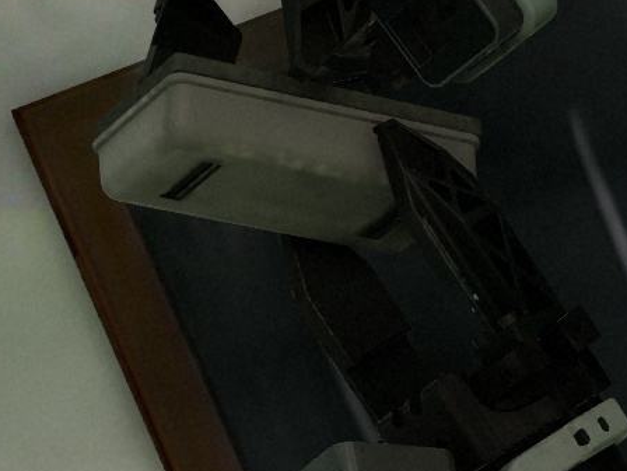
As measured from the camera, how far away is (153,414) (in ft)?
4.706

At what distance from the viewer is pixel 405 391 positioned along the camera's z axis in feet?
4.328

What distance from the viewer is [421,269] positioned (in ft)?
4.782

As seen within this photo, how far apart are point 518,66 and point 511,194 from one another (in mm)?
50

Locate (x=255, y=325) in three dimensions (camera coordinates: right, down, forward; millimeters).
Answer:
(-20, 31, 1451)

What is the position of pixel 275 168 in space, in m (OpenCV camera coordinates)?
(-0.011, -0.020, 1.263)

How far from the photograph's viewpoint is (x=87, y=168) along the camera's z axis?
1.478m

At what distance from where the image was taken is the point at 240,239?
146.6 centimetres

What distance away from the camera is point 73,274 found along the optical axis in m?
1.467

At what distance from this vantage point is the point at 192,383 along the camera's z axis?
4.721 ft

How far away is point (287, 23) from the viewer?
125.9cm

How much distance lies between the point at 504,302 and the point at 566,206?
0.212 metres

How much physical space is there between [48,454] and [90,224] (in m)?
0.084

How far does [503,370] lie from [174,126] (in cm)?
12.0

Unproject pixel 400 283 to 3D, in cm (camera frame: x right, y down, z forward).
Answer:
(3.0, 1.6, 145.6)

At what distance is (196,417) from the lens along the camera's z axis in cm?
143.3
